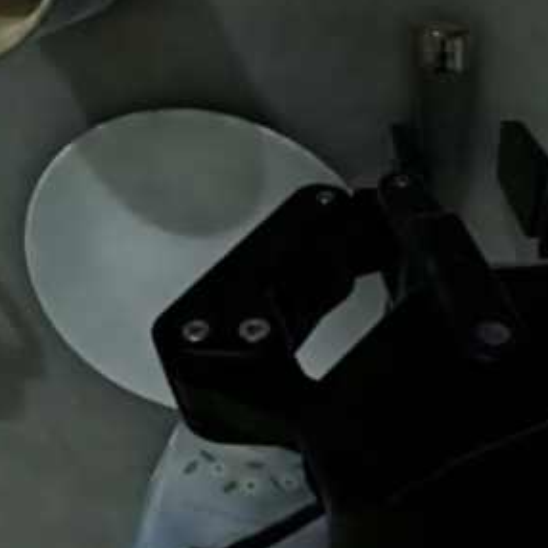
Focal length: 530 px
pixel [345, 62] camera range (inches)	6
range to pixel [336, 420] (inches)	3
distance pixel [43, 514] to pixel [37, 192] (inches)	12
pixel [43, 514] depth from viewpoint (inches)	14
depth offset pixel [261, 479] relative to pixel [223, 374] (inches)	7
pixel [345, 62] / pixel [336, 420] distance (inches)	5
camera range to pixel [347, 77] (inches)	6
